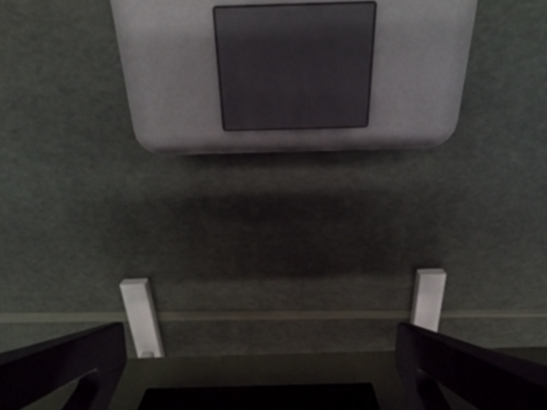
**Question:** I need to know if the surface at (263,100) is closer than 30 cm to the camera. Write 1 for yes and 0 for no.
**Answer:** 0

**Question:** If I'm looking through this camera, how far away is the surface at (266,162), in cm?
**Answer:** Roughly 66.6 cm.

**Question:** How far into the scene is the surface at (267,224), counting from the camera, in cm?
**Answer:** Roughly 71.4 cm.

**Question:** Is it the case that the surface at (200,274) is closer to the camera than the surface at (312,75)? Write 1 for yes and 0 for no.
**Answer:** 0

